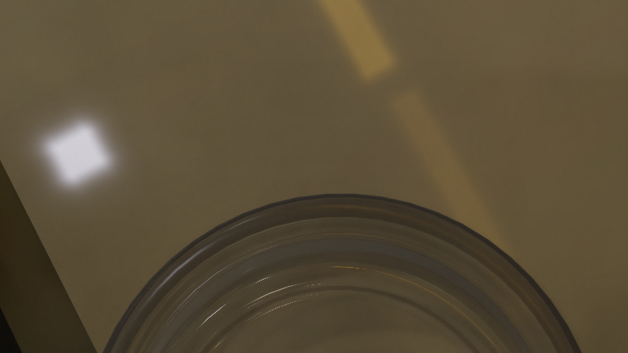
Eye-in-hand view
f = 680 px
1. Estimate the distance between the camera and point (28, 298).
From the viewpoint of this photo, point (28, 298) is 25.3 centimetres away.
2. How far does point (77, 325) lie from the point of view of this shot?
The distance between the lens and point (77, 325) is 25.1 centimetres.
3. How far away from the viewer does point (29, 301) sit?
Point (29, 301) appears at a camera distance of 25.3 centimetres.
4. From where this photo was taken, how far away is point (39, 310)?
Point (39, 310) sits 25.2 centimetres from the camera.
5. how far is point (53, 308) from point (29, 301) in real life
The distance separating point (29, 301) and point (53, 308) is roughly 0.9 centimetres.
6. Where along the depth axis is point (16, 225), counting from the camera?
The photo places point (16, 225) at a depth of 25.6 centimetres.
7. Distance between point (77, 325) and point (47, 331) please
Taking depth into account, point (77, 325) and point (47, 331) are 1.1 centimetres apart.
